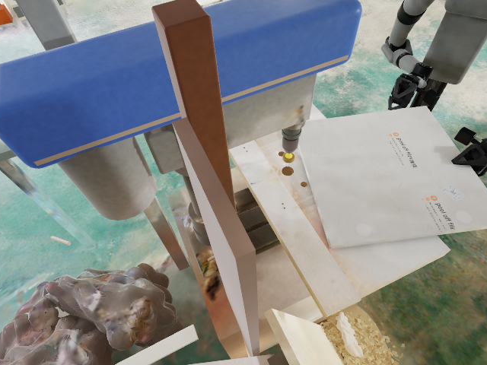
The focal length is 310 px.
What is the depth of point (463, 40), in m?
1.166
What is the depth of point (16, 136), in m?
0.427
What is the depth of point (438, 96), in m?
1.017
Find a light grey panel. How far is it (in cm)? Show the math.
Position in the image: (396, 157)
Endpoints: (310, 186), (470, 165)
Size in the image = √((470 − 310)² + (186 − 165)²) = 161 px
Physical size ≈ 45.1 cm
Distance from the camera = focal length × physical size ÷ size in the image = 310 × 45.1 ÷ 161 = 86.8 cm
